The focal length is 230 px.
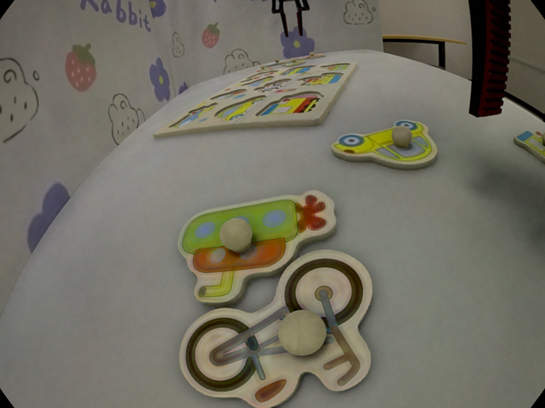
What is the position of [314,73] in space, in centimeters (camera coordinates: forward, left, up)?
(31.0, -6.5, 20.4)

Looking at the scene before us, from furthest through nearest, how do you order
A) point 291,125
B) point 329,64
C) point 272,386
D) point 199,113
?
point 329,64 > point 199,113 > point 291,125 > point 272,386

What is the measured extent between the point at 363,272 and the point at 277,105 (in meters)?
0.202

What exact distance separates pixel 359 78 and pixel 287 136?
19.6 centimetres

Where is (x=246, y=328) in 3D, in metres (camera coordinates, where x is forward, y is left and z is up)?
(0.064, 0.008, -0.040)

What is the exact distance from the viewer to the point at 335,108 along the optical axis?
0.638 ft

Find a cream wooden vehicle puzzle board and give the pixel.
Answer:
(247, 103)

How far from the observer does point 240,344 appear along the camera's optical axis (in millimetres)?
61

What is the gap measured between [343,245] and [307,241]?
1.4 cm

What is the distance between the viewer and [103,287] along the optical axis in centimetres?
9.5

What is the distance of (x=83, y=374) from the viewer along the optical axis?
0.185ft

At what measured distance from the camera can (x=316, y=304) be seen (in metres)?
0.066

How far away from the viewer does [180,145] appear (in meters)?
0.217

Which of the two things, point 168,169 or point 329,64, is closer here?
point 168,169

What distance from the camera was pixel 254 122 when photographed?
7.52 inches

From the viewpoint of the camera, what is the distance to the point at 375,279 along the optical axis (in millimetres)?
71

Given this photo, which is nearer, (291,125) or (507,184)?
(507,184)

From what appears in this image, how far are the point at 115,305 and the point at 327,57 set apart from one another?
63.2cm
